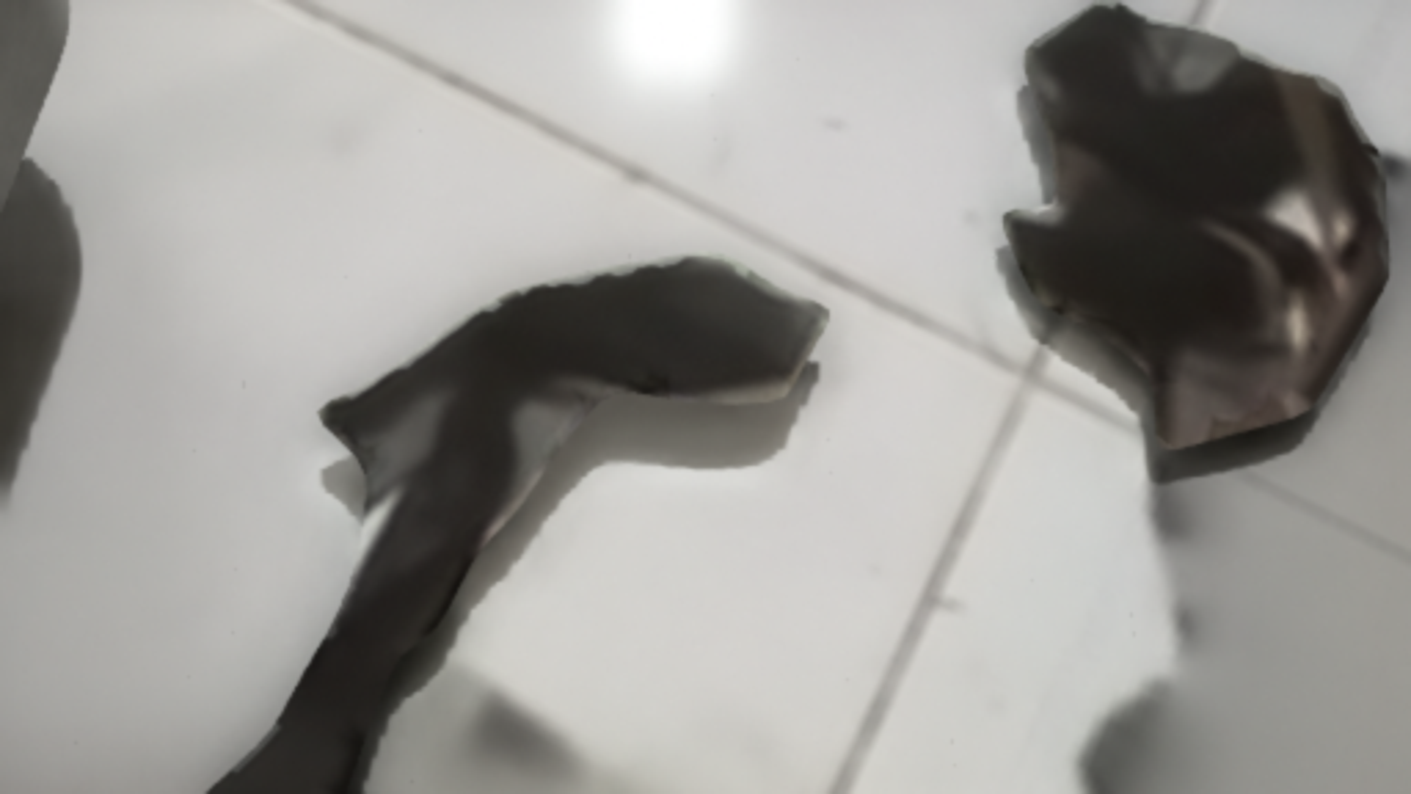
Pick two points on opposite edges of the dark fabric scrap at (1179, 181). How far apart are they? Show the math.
True size: about 13.7 cm
Edges: (1053, 28), (1336, 372)
Size in pixels = sqrt((1336 - 1053)^2 + (372 - 28)^2) = 445 px
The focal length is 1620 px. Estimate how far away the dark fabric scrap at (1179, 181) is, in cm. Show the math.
Depth = focal length * true size / size in pixels = 1620 * 13.7 / 445 = 49.9 cm
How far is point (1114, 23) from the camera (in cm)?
51.2
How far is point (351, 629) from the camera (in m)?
0.429
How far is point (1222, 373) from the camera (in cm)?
47.3
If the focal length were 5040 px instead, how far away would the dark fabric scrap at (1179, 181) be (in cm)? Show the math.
Depth = focal length * true size / size in pixels = 5040 * 13.7 / 445 = 155.2 cm
